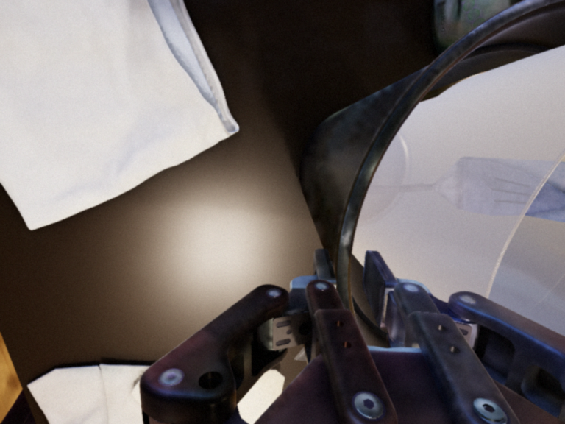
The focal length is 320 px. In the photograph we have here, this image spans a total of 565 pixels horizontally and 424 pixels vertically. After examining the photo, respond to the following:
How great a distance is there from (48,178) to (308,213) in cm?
31.5

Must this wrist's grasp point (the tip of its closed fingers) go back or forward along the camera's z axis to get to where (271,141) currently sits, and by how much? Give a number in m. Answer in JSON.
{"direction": "forward", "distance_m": 0.250}

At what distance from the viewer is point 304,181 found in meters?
0.373

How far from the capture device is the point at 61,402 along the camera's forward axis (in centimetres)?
44.8

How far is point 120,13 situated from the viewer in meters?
0.325

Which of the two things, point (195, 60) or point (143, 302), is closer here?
point (195, 60)

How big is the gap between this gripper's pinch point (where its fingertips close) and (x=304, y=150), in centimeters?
26.8

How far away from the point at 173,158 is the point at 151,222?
0.315 feet

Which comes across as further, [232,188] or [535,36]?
[232,188]

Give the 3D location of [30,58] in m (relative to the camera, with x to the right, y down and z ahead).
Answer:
(-0.255, -0.155, 0.328)

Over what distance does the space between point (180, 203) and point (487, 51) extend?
1.137 feet

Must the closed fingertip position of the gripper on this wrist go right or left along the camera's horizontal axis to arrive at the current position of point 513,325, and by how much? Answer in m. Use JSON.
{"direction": "right", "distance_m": 0.040}

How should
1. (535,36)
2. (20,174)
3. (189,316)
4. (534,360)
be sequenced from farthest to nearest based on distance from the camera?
(189,316), (20,174), (535,36), (534,360)

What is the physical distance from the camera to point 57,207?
363 millimetres

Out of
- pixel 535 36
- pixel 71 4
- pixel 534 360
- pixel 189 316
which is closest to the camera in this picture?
pixel 534 360

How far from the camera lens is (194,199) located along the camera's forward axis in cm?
41.8

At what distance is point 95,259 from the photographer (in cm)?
41.1

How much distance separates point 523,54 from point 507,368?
0.746ft

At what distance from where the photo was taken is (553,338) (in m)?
0.097

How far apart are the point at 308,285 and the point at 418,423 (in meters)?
0.060

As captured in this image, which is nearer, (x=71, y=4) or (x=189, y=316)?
(x=71, y=4)

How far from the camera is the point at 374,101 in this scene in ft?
0.798

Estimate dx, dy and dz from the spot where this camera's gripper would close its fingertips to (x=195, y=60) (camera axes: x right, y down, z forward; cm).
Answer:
(-12.6, -19.0, 17.7)

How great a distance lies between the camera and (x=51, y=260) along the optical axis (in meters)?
0.399

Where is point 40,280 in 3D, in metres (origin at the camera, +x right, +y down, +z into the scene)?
(-0.300, 0.085, 0.403)

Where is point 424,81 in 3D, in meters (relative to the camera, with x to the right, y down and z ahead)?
(0.068, -0.062, 0.154)

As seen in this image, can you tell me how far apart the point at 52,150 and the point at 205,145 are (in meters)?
0.162
